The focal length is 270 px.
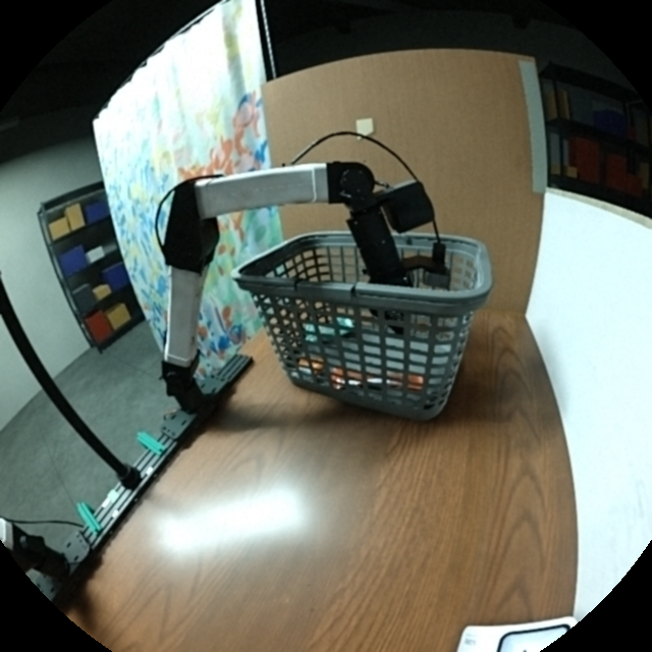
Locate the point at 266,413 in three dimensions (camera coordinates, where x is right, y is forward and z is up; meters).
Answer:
(-0.127, 0.542, -0.185)

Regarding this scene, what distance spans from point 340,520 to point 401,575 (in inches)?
5.04

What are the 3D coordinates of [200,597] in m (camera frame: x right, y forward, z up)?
(-0.184, 0.215, -0.397)

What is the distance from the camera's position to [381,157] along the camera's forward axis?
2.096 feet

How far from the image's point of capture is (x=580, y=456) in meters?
0.271

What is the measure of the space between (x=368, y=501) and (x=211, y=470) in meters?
0.291

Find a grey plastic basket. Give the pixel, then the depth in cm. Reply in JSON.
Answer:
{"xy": [413, 345], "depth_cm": 62.4}

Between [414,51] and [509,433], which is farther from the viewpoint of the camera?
[414,51]

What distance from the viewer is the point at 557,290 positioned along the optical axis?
0.469m

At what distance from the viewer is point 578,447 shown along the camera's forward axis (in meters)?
0.287

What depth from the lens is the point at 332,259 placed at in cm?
86.3

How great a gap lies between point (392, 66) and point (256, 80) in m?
0.455

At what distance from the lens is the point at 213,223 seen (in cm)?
38.9

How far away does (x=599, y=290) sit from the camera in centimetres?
29.2

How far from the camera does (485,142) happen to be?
50.2 cm

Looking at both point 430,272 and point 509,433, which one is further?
point 509,433

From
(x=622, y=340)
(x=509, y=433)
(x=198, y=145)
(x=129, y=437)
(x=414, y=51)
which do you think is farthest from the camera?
(x=129, y=437)

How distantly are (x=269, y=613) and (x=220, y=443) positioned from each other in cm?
34.1
